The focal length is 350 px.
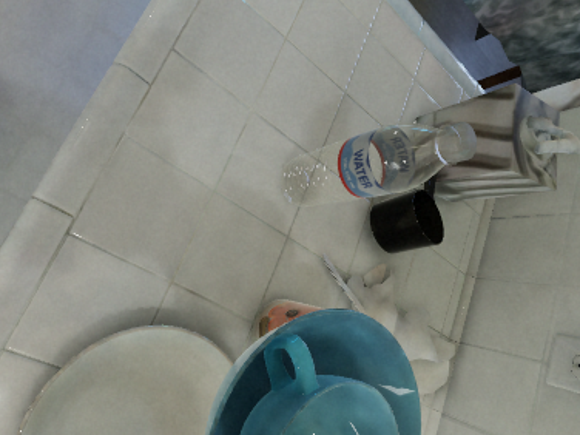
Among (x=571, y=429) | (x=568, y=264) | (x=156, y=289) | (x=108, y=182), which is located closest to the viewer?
(x=108, y=182)

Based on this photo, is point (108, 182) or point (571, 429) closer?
point (108, 182)

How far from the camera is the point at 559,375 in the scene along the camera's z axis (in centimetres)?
52.1

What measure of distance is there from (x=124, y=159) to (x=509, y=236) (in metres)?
0.617

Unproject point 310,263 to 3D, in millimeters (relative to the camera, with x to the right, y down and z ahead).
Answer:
(17, 59, 458)

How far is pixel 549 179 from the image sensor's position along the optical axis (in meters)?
0.549

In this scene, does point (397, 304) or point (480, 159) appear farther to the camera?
point (397, 304)

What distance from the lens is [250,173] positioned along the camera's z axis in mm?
411

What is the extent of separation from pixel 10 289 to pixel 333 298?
1.220 ft

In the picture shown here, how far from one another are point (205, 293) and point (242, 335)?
68 mm

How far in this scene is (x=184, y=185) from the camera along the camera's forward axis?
1.170 ft

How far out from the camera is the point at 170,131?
351 mm

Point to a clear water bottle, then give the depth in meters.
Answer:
(408, 156), 0.315 meters

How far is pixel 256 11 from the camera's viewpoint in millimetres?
434

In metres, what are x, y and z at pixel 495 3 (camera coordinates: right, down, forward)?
(0.764, -0.844, 1.660)

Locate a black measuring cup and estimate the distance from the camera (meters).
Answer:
(392, 218), 0.485 meters

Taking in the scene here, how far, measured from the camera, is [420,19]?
2.072ft

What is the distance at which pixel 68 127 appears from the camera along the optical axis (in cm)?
104.5

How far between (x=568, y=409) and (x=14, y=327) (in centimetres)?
62.7
